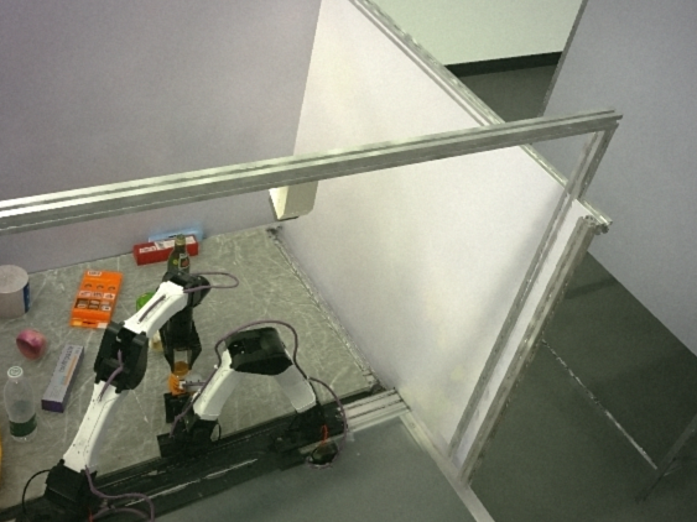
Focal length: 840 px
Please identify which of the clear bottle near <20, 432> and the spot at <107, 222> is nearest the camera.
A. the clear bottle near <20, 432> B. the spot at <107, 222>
A
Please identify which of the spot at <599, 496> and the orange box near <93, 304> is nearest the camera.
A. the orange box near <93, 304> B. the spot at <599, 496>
A
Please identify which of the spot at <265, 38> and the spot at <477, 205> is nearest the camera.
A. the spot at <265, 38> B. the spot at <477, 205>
B
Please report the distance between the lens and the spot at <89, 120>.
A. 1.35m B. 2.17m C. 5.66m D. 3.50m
B
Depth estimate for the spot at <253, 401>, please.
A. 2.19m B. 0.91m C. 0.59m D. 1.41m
A
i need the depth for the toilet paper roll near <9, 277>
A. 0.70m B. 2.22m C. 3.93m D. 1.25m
B
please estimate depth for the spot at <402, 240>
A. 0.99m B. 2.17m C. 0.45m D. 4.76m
B
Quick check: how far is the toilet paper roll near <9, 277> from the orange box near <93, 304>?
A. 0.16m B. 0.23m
B
